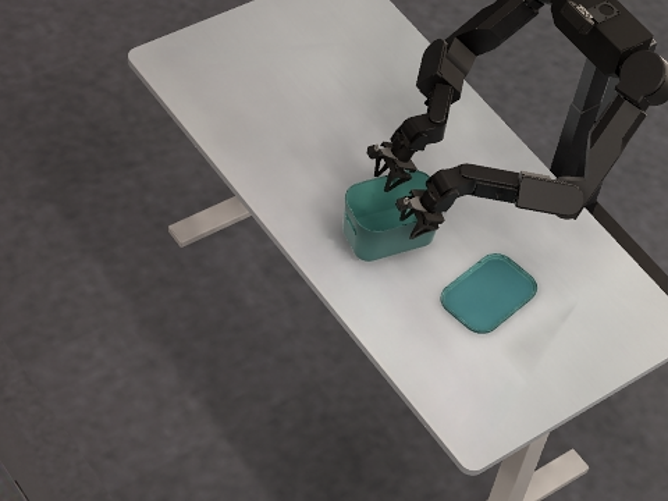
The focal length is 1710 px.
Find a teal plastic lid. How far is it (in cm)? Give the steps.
Pixel: (480, 309)
Endpoints: (468, 268), (509, 318)
Size in pixels = √((509 − 468)² + (318 − 268)²) = 65 px
True size ≈ 17.8 cm
Distance from the camera = focal length × true size ÷ size in pixels = 1710 × 17.8 ÷ 65 = 468.3 cm
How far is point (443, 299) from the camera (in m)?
4.453
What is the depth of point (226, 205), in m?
5.481
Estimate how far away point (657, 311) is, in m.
4.555
